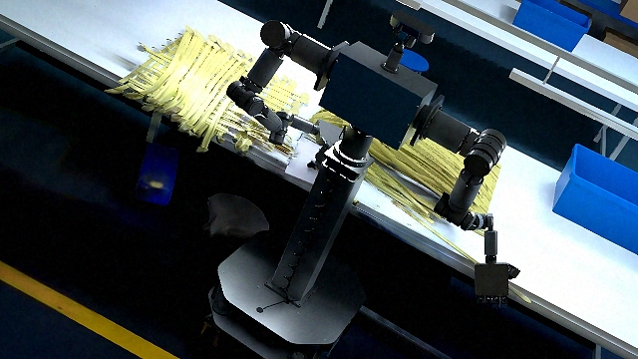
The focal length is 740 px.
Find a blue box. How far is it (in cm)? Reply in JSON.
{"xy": [164, 172], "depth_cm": 360.6}
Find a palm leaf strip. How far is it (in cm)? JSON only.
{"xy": [379, 187], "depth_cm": 318.1}
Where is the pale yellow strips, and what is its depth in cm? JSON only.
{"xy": [187, 126], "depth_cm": 310.0}
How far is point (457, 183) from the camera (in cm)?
250.5
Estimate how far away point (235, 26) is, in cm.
402.8
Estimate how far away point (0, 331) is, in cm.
289.8
